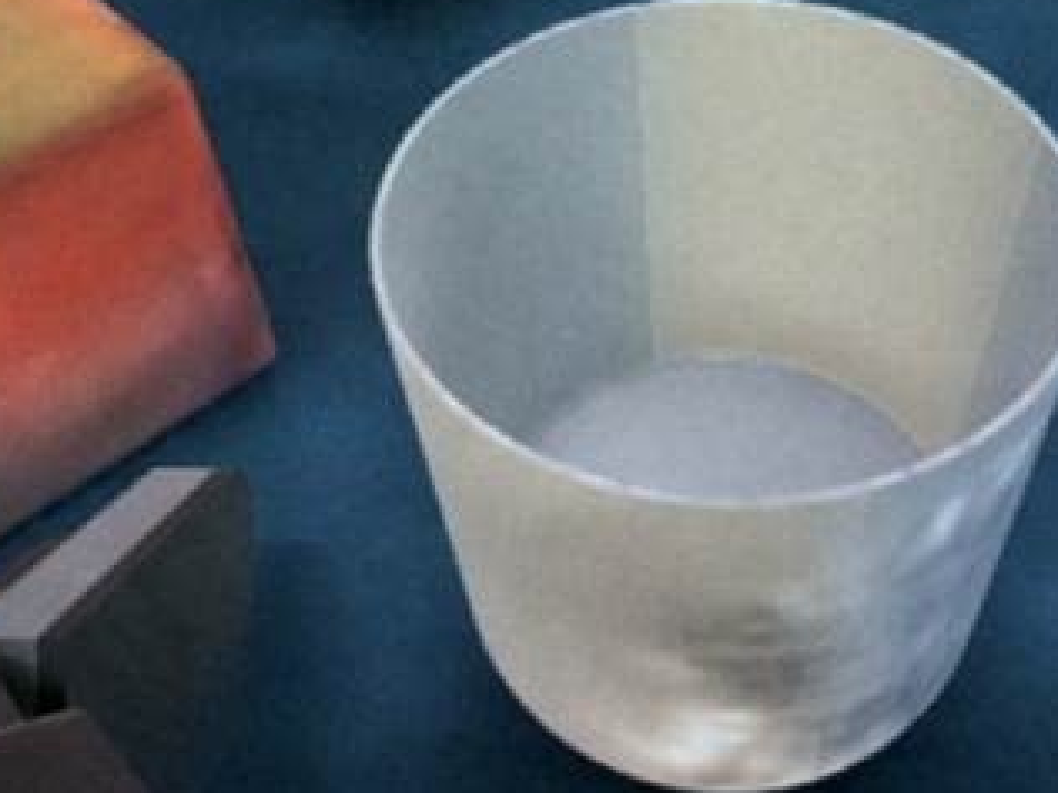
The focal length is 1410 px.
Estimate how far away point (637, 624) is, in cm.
9.9
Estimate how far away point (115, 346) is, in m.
0.137
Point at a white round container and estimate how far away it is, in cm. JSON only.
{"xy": [600, 269], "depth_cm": 14.1}
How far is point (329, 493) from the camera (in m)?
0.143
